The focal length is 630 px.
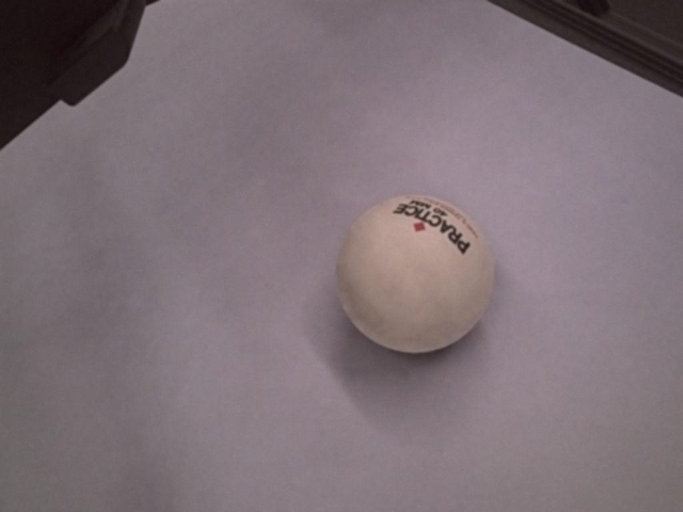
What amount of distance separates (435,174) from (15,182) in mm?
159

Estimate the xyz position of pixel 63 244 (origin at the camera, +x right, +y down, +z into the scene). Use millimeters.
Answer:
(-95, -4, 218)

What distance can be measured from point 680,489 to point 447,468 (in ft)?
0.17

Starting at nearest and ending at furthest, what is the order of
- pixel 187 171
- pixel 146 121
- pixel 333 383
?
1. pixel 333 383
2. pixel 187 171
3. pixel 146 121

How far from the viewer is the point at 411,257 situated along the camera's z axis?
0.14 meters

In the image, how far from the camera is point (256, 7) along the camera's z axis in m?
0.30

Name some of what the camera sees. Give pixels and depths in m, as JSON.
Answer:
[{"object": "white table tennis ball", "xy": [389, 271], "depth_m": 0.144}]

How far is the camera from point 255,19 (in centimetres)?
29.7

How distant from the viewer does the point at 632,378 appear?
0.519 ft

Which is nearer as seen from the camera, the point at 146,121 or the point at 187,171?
the point at 187,171

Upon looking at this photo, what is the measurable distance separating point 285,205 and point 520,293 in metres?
0.08

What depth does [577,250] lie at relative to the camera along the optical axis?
0.610ft

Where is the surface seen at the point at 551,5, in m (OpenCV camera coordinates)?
(0.465, -0.555, 1.401)

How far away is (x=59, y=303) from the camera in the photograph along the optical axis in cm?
20.1

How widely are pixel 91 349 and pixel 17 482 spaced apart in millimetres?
40

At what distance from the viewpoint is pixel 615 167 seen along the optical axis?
0.20 metres

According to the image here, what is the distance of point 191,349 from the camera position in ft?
0.60

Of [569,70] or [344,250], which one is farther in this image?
[569,70]
